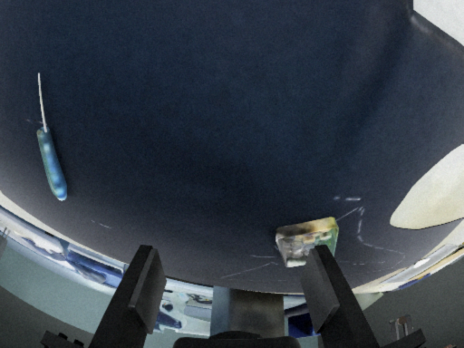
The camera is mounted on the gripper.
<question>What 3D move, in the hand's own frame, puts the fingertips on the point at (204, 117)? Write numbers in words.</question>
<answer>two centimetres left / seven centimetres up / five centimetres forward</answer>
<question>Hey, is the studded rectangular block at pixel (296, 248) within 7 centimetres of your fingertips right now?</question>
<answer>no</answer>
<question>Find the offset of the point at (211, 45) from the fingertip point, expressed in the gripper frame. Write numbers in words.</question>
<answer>one centimetre left / eleven centimetres up / three centimetres forward</answer>
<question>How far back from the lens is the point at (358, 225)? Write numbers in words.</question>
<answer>twenty centimetres</answer>
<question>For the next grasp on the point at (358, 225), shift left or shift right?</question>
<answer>right</answer>
